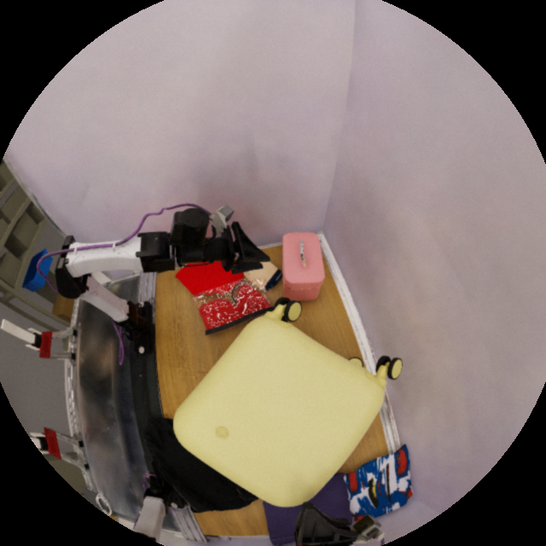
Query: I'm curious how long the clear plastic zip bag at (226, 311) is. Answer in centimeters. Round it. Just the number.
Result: 25
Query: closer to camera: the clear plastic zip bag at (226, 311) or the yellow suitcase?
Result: yellow suitcase
